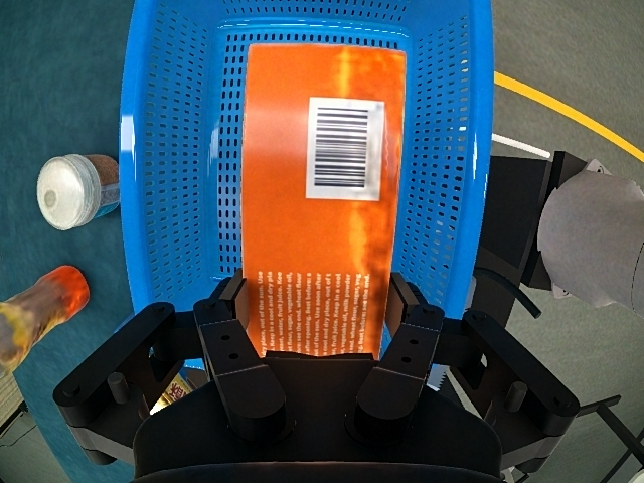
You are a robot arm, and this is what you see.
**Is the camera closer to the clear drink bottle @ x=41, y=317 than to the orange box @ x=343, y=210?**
No.

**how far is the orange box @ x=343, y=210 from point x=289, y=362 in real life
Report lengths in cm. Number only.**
6.7

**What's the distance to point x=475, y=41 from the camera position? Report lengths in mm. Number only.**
180

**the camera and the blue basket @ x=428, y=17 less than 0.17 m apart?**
No.

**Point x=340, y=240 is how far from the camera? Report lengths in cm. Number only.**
13.2

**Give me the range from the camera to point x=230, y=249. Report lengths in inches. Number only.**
12.6

